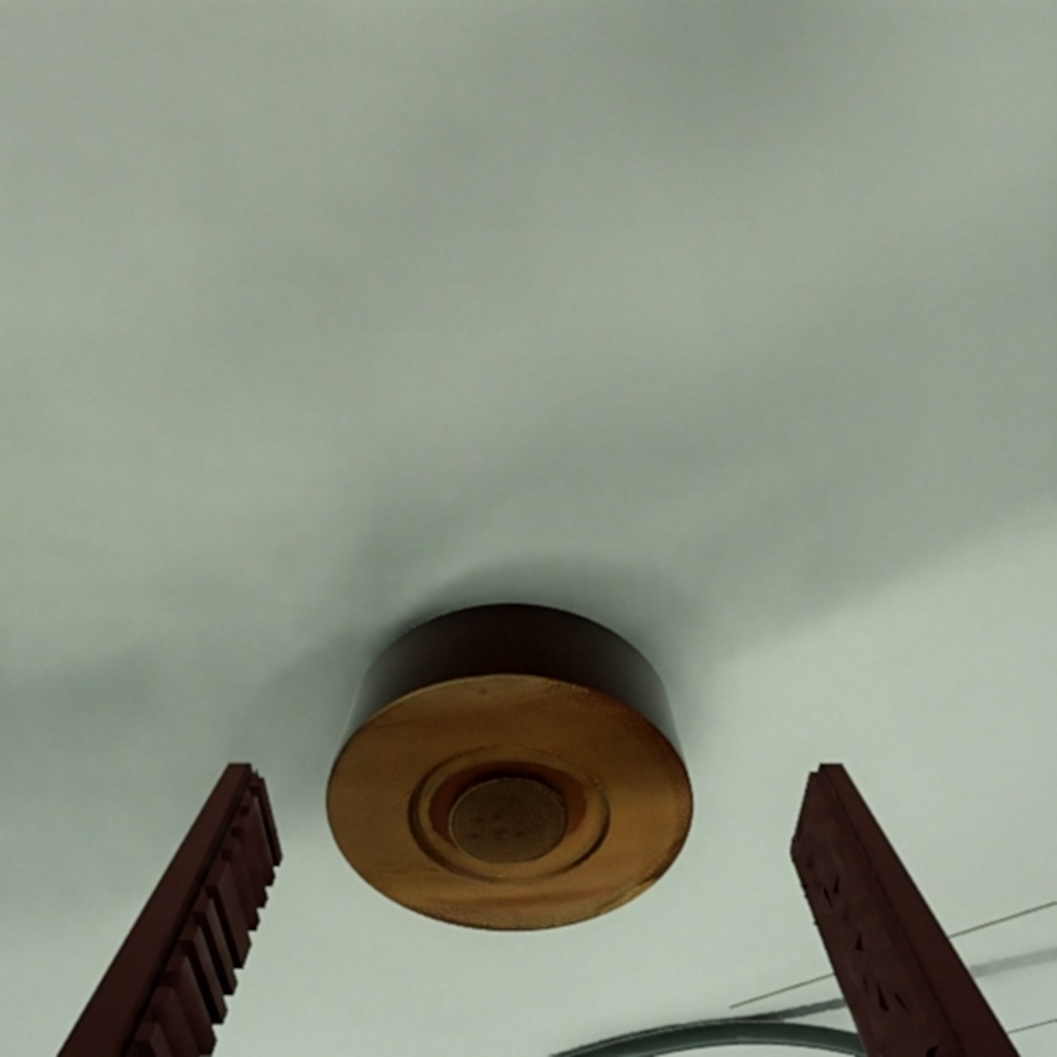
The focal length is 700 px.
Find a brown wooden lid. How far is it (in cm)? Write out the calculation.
Position in the image: (488, 730)
Opposite edges: (332, 767), (686, 767)
Size in the image = 686 − 332 = 354 px
Actual size ≈ 7.3 cm
Distance from the camera = focal length × actual size / size in the image = 700 × 7.3 / 354 = 14.4 cm
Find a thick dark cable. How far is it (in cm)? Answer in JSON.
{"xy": [808, 1033], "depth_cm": 22.7}
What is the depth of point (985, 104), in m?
0.11
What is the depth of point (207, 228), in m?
0.12
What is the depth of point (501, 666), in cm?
13.6
